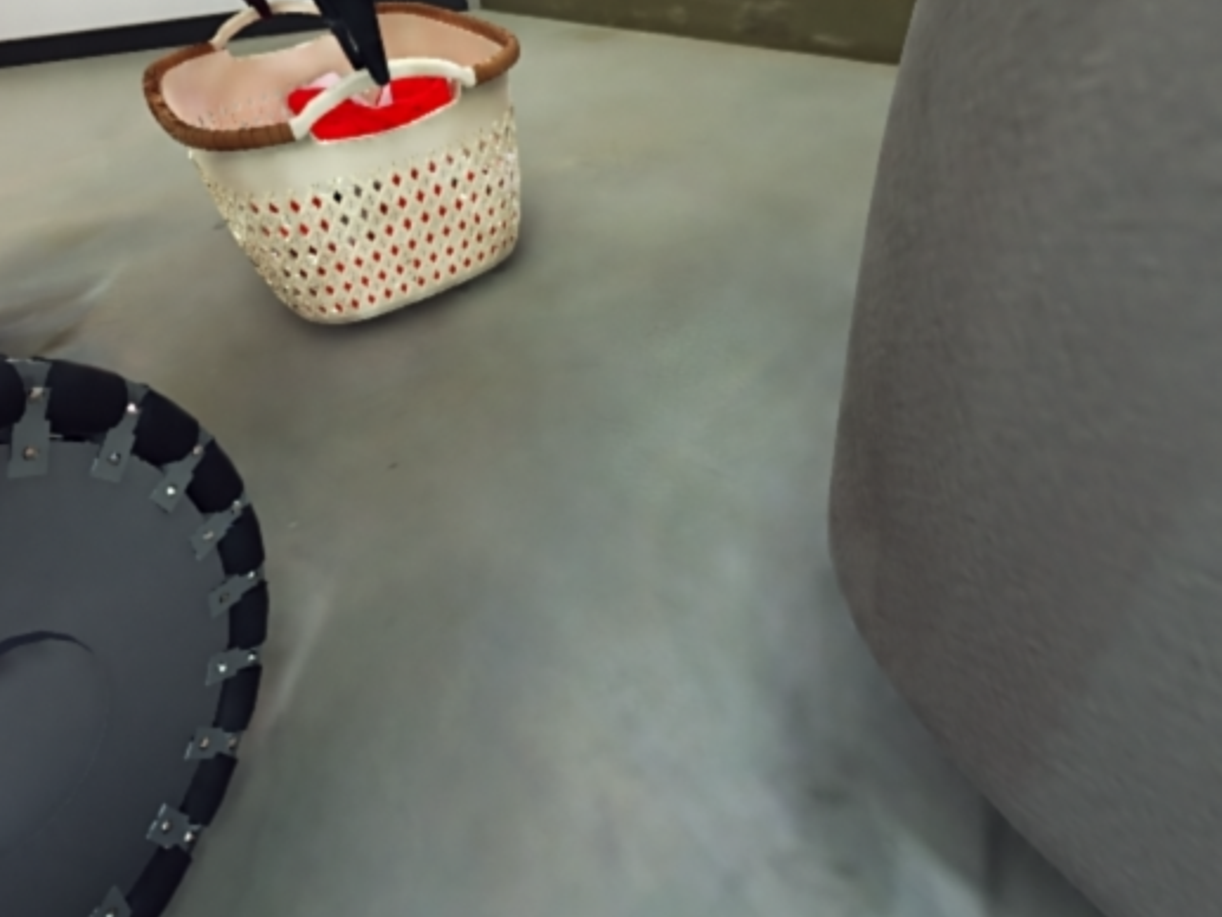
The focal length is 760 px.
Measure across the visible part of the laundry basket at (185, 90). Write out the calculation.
Physical span ≈ 20.6 cm
Opposite edges: (196, 169), (517, 157)
Span in pixels = sqrt((517 - 196)^2 + (169 - 157)^2) = 321 px
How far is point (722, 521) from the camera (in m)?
0.358
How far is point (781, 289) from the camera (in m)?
0.506
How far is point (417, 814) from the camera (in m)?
0.271
